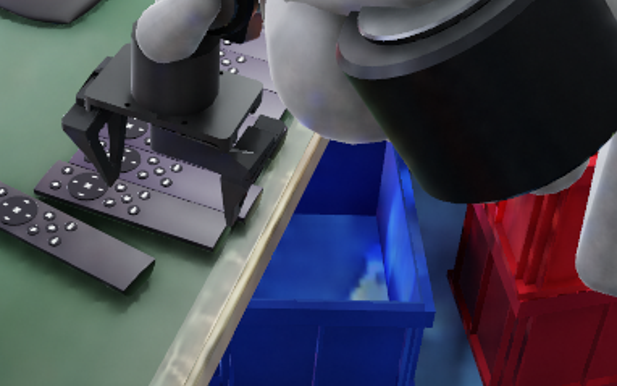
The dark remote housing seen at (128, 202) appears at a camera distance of 1.02 m.
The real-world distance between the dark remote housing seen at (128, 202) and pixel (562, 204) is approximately 0.82 m.
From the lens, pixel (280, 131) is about 0.81 m away.
